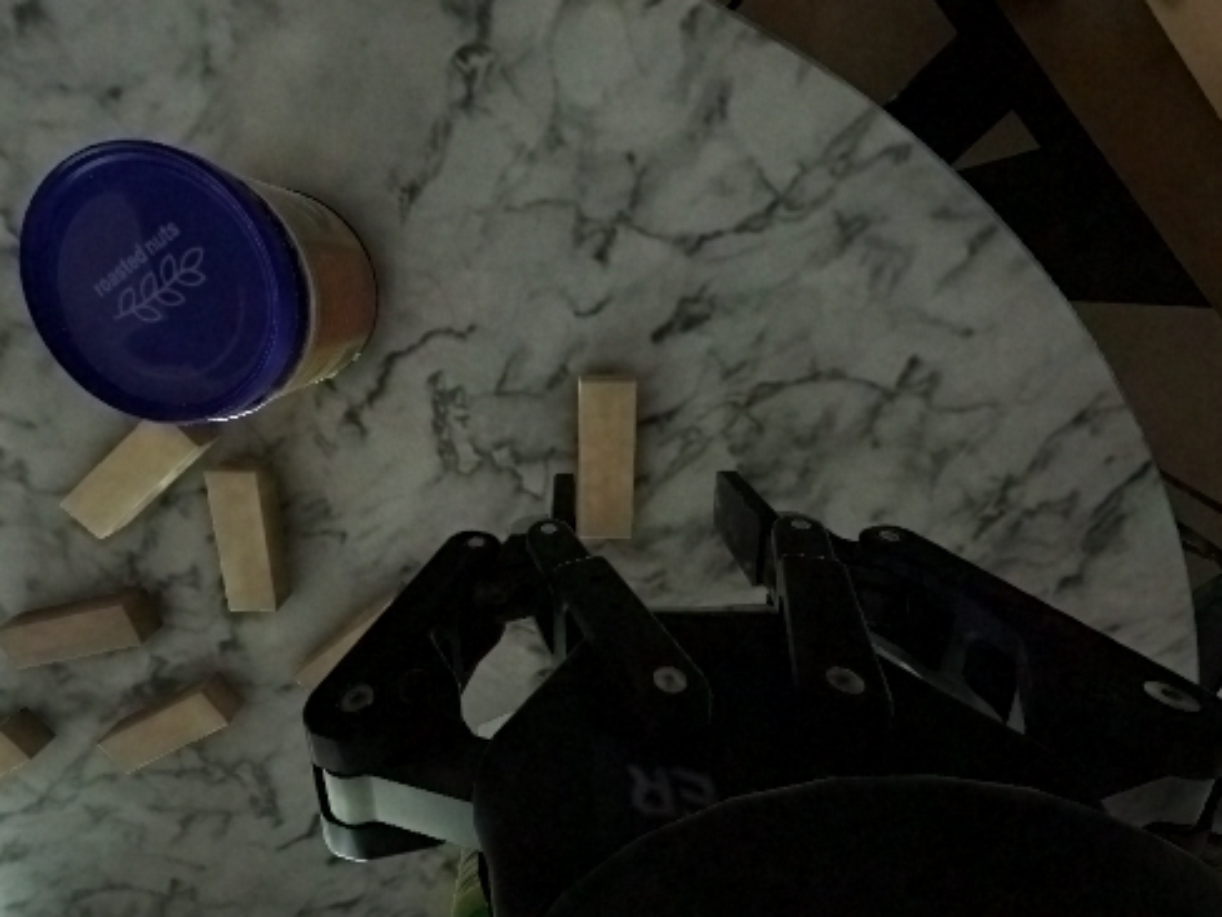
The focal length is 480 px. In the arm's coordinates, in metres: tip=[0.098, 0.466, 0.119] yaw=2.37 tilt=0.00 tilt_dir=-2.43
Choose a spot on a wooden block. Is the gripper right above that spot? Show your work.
Wooden block: at (597, 507)
Where the gripper would land: (625, 450)
Offset right in the image ≈ -0.012 m
Offset up in the image ≈ -0.027 m
Image right, in the arm's axes = (cos(yaw), sin(yaw)) = (cos(2.37), sin(2.37)) = (-0.717, 0.697)
Image up, in the arm's axes = (-sin(yaw), cos(yaw)) = (-0.697, -0.717)
Move = offset right · image right + offset up · image up = -0.012 · (-0.717, 0.697) + (-0.027) · (-0.697, -0.717) = (0.027, 0.011) m
New position = tip + move = (0.098, 0.466) + (0.027, 0.011) = (0.125, 0.477) m
Distance to move = √(0.027² + 0.011²) = 0.029 m
Lined up (within 0.02 m)? 0.029 ≥ 0.02, so no
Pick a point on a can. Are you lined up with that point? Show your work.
Can: at (351, 281)
Where the gripper would land: (625, 450)
Offset right in the image ≈ -0.109 m
Offset up in the image ≈ 0.076 m
Image right, in the arm's axes = (cos(yaw), sin(yaw)) = (cos(2.37), sin(2.37)) = (-0.717, 0.697)
Image up, in the arm's axes = (-sin(yaw), cos(yaw)) = (-0.697, -0.717)
Move = offset right · image right + offset up · image up = -0.109 · (-0.717, 0.697) + 0.076 · (-0.697, -0.717) = (0.025, -0.130) m
New position = tip + move = (0.098, 0.466) + (0.025, -0.130) = (0.123, 0.336) m
Distance to move = √(0.025² + (-0.130)²) = 0.132 m
Lined up (within 0.02 m)? 0.132 ≥ 0.02, so no
